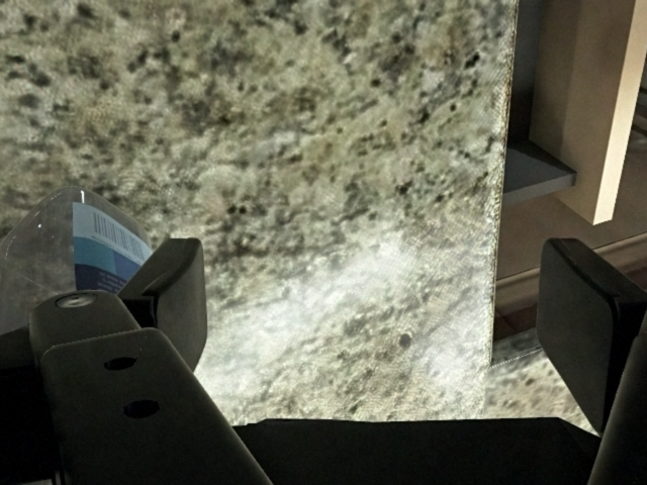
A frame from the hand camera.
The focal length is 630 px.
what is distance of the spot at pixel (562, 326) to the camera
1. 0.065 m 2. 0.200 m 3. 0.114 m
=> 3
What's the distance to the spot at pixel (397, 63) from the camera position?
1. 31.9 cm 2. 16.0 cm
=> 1
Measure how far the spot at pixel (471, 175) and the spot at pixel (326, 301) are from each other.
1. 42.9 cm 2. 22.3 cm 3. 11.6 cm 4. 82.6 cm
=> 3
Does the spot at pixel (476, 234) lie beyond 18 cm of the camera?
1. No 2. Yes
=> 2
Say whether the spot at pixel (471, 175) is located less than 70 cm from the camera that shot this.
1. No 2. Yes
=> 2
